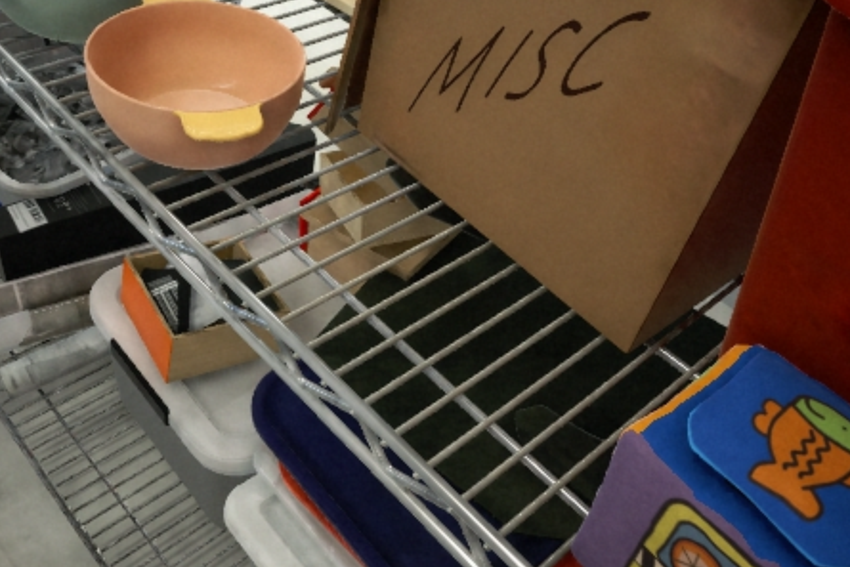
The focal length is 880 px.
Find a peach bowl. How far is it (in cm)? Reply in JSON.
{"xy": [157, 83], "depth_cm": 53.0}
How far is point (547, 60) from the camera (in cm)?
39.8
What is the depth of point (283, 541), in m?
0.777
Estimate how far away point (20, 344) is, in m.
1.102
